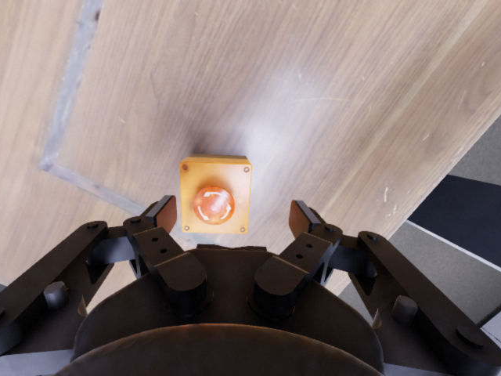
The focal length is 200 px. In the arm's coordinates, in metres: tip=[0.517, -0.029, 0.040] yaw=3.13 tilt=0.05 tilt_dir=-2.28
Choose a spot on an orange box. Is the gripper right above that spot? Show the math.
Orange box: pixel (213, 207)
Spot straight below the gripper: (232, 189)
Gap right in the picture ~ -0.018 m
Gap up in the picture ~ -0.012 m
Picture right, in the arm's axes = (cos(yaw), sin(yaw)) = (cos(3.13), sin(3.13)) = (-1.000, 0.012)
Picture up, in the arm's axes = (-sin(yaw), cos(yaw)) = (-0.012, -1.000)
Move = gap right * picture right + gap up * picture up = -0.018 * (-1.000, 0.012) + (-0.012) * (-0.012, -1.000) = (0.018, 0.012) m
Target = tip + move = (0.517, -0.029) + (0.018, 0.012) = (0.535, -0.017) m
Length of the move = sqrt(0.018**2 + 0.012**2) = 0.022 m
Lined up (within 0.02 m)? 0.022 >= 0.02, so no
